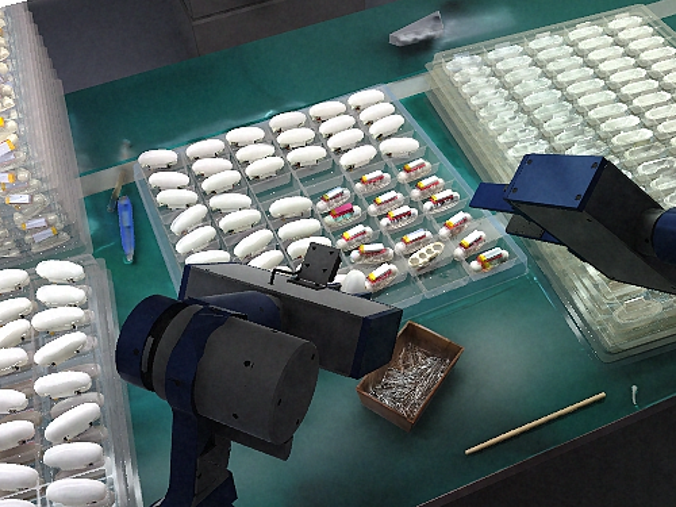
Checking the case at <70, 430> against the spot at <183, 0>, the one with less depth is the case at <70, 430>.
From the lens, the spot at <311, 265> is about 573 mm away.
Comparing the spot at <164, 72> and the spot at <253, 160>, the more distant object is the spot at <164, 72>.
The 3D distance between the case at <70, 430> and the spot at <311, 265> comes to 374 mm.
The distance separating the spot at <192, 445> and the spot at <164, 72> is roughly 1060 mm.
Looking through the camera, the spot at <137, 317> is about 362 mm away.
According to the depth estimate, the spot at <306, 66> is 1284 mm from the camera.
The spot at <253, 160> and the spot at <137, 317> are 756 mm apart.
